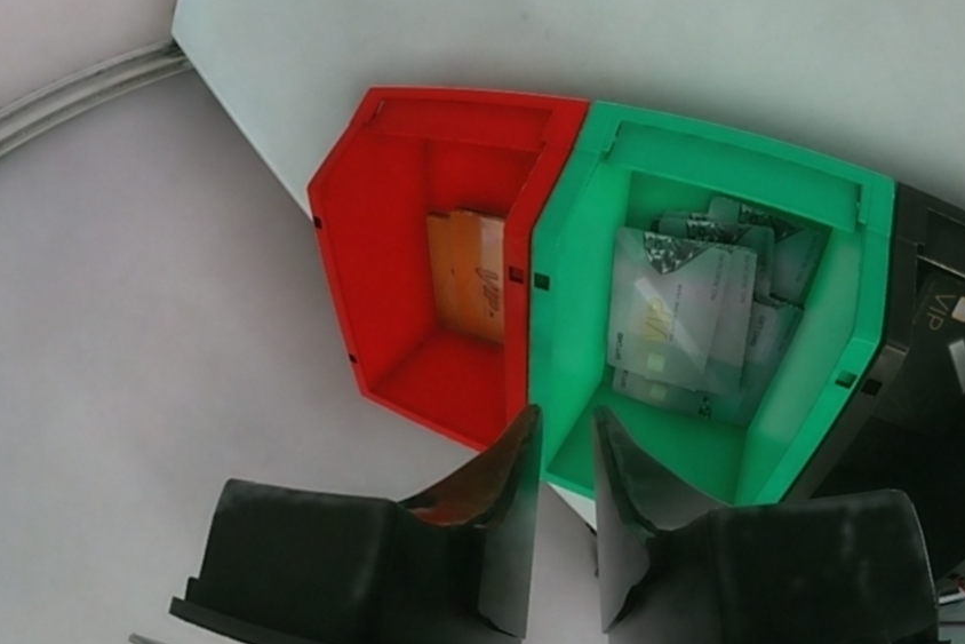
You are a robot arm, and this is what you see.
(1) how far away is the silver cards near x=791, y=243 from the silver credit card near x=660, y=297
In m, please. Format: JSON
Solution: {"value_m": 0.069}
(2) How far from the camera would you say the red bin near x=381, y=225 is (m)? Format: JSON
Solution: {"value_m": 0.243}
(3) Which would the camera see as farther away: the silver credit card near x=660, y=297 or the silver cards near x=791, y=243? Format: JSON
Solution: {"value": "silver credit card"}
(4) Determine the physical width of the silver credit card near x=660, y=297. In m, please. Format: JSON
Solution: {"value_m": 0.053}
